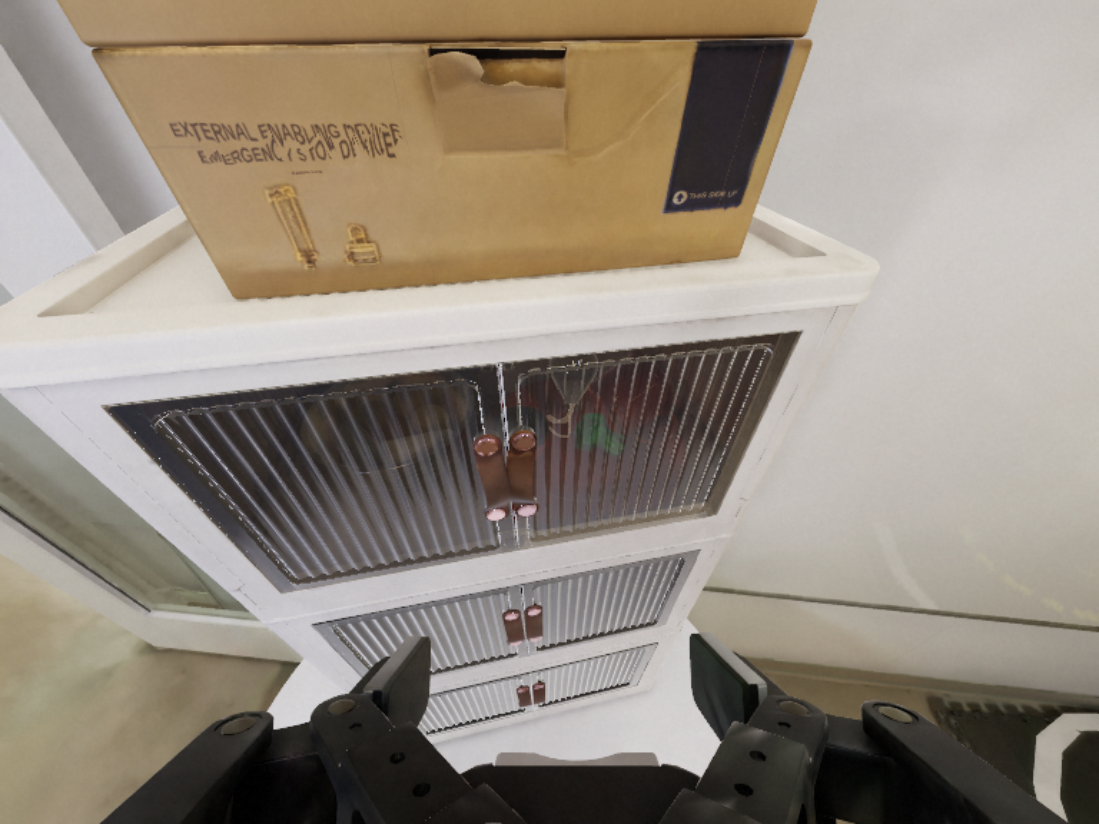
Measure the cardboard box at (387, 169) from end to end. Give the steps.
Actual size ≈ 31.1 cm
Edges: (160, 173), (771, 164)
Size in pixels = sqrt((771 - 160)^2 + (173 - 164)^2) = 611 px
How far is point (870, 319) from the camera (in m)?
0.568
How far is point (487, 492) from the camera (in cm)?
27.8
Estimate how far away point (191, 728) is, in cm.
130.7
